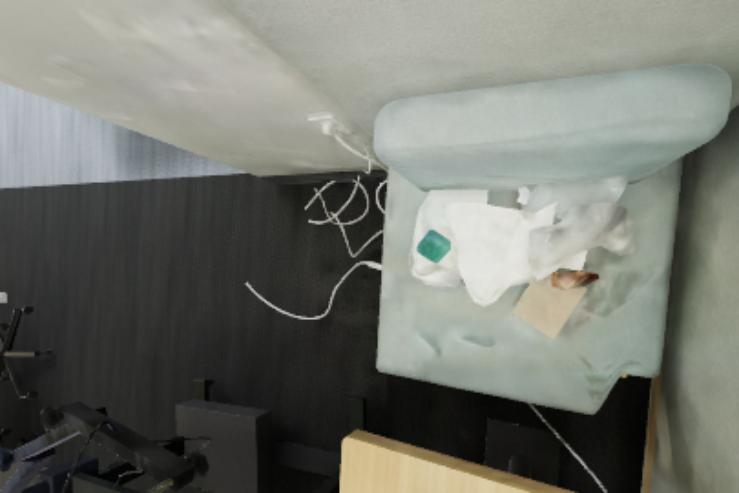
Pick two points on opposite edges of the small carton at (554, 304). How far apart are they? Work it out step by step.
True size ~ 9.5 cm
Edges: (527, 287), (570, 314)
Size in the image = sqrt((570 - 527)**2 + (314 - 287)**2) = 51 px
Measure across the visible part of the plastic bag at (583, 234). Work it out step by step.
True size ~ 19.8 cm
Edges: (529, 251), (633, 220)
Size in the image = sqrt((633 - 529)**2 + (251 - 220)**2) = 109 px
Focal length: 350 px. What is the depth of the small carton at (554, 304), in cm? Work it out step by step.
Depth = focal length * true size / size in the image = 350 * 9.5 / 51 = 65.2 cm
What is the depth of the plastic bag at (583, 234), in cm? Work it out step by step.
Depth = focal length * true size / size in the image = 350 * 19.8 / 109 = 63.6 cm
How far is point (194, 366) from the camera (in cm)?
182.1
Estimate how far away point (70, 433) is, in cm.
52.0
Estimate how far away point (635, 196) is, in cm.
68.3
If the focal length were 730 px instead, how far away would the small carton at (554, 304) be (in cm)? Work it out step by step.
Depth = focal length * true size / size in the image = 730 * 9.5 / 51 = 136.0 cm
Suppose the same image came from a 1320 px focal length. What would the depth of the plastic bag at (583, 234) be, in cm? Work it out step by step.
Depth = focal length * true size / size in the image = 1320 * 19.8 / 109 = 239.8 cm
